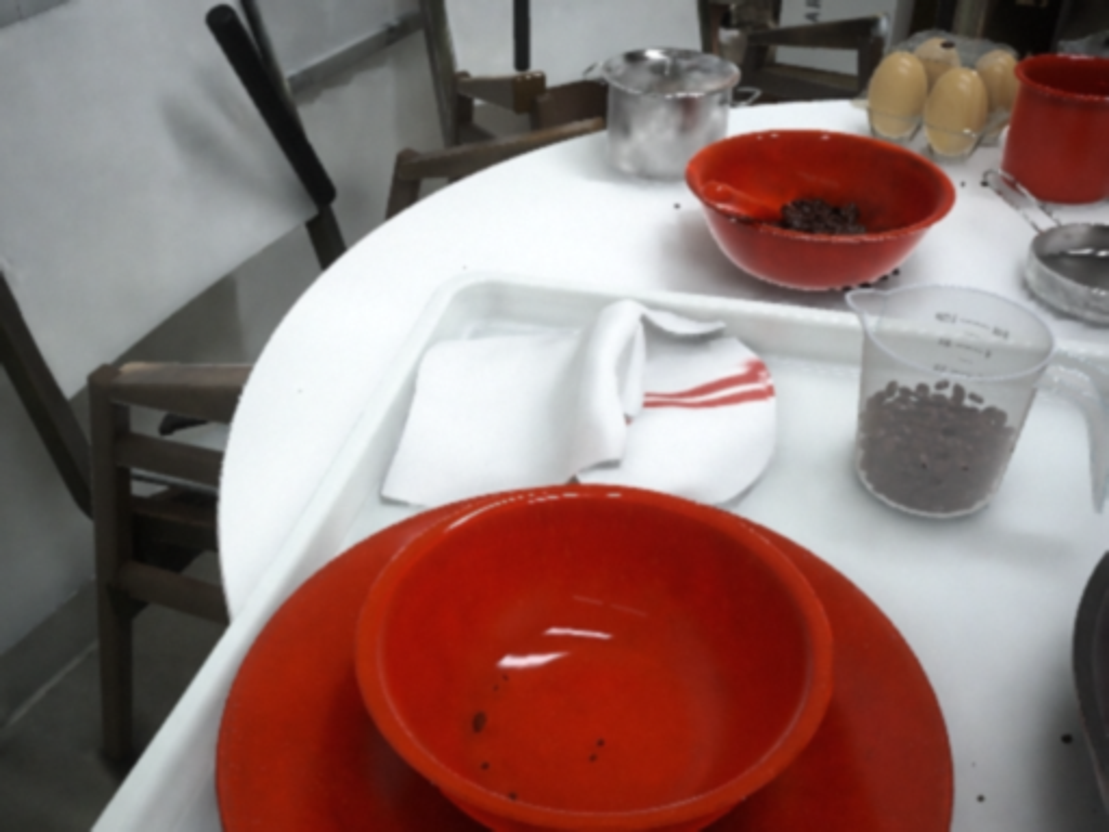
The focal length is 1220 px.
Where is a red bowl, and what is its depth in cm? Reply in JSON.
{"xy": [824, 170], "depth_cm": 81.7}
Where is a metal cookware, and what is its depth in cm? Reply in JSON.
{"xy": [655, 70], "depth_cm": 87.7}
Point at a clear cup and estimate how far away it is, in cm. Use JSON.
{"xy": [928, 354], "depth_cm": 59.3}
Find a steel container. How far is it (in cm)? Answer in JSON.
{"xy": [635, 126], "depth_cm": 86.4}
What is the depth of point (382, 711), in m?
0.387
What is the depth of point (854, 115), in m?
0.994
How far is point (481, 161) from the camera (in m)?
1.283
